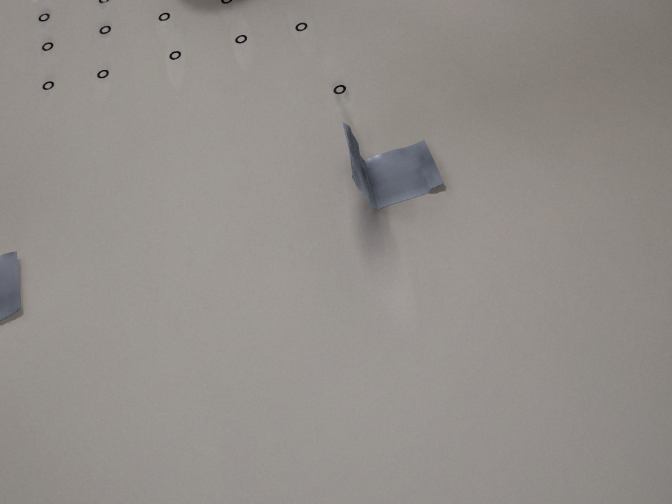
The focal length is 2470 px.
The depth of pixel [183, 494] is 101.0 cm.
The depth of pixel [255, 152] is 116.1 cm.
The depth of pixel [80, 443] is 104.7 cm.
